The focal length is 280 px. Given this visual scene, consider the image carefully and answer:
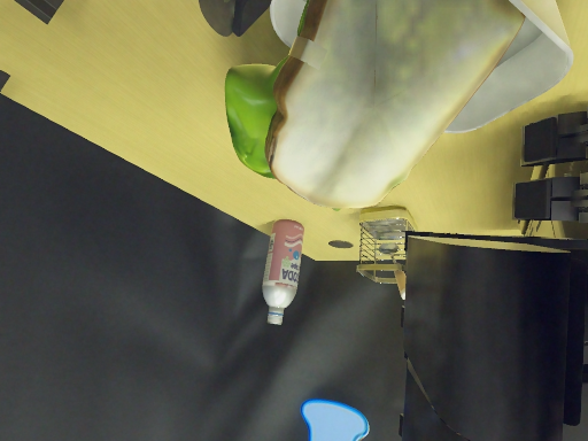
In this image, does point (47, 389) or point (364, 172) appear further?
point (47, 389)

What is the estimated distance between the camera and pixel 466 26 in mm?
134

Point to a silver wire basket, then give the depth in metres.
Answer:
[370,219], 0.435 metres

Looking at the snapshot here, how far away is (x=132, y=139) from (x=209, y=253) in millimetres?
723

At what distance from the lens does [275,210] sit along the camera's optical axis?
0.512m

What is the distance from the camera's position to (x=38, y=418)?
1.972 ft

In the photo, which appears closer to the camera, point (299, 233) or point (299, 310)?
point (299, 233)

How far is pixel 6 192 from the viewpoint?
602mm

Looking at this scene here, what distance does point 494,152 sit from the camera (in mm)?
284

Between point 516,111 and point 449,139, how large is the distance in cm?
5.4

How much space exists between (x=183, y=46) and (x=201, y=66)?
0.019 m

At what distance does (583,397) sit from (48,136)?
0.944 meters

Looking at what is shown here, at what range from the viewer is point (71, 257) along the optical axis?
2.288ft

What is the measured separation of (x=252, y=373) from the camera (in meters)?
0.814

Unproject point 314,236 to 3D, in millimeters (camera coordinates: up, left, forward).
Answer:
(-35, -45, 621)

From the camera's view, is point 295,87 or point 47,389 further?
point 47,389

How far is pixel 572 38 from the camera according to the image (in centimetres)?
17.6

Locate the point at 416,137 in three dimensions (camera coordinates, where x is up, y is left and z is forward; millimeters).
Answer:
(49, -72, 164)
